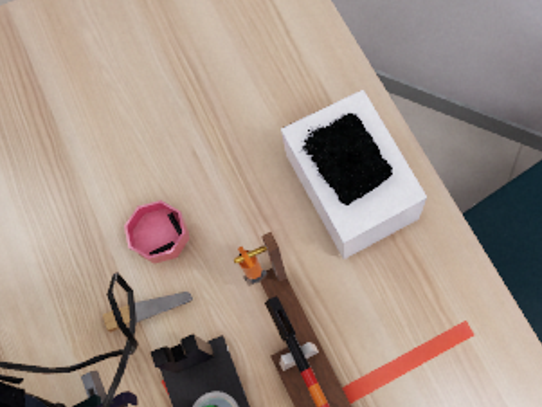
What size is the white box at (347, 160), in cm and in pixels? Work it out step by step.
True size ≈ 16.6 cm
Opposite edges: (320, 110), (388, 234)
Size in the image = √((388 - 320)² + (234 - 110)²) = 141 px
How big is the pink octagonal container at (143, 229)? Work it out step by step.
True size ≈ 7.2 cm
Opposite edges: (131, 214), (182, 248)
Size in the image = √((182 - 131)² + (248 - 214)²) = 61 px
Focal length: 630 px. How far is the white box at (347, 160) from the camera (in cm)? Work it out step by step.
Distance from the camera = focal length × true size / size in the image = 630 × 16.6 / 141 = 74.2 cm
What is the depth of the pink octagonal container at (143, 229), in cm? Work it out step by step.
Distance from the camera = focal length × true size / size in the image = 630 × 7.2 / 61 = 74.4 cm
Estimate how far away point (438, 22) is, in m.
1.303
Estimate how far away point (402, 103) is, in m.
1.621
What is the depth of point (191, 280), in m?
0.745
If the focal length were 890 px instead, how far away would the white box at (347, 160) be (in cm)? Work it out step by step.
Distance from the camera = focal length × true size / size in the image = 890 × 16.6 / 141 = 104.8 cm
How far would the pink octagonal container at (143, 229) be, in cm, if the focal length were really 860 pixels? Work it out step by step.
Distance from the camera = focal length × true size / size in the image = 860 × 7.2 / 61 = 101.5 cm
